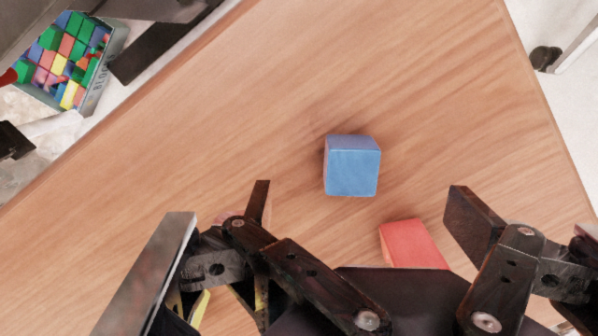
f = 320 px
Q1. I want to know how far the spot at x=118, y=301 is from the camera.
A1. About 7.2 cm.

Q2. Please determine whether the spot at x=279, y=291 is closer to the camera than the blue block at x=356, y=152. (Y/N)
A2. Y

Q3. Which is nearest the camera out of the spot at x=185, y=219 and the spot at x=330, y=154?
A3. Should be the spot at x=185, y=219.

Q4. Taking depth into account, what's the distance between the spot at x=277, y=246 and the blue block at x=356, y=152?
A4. approx 10.1 cm

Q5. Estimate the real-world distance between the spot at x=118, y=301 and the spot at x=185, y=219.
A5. It's about 3.6 cm.

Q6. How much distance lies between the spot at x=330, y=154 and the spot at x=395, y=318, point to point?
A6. About 11.3 cm.

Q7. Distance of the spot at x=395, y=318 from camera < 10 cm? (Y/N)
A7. Y

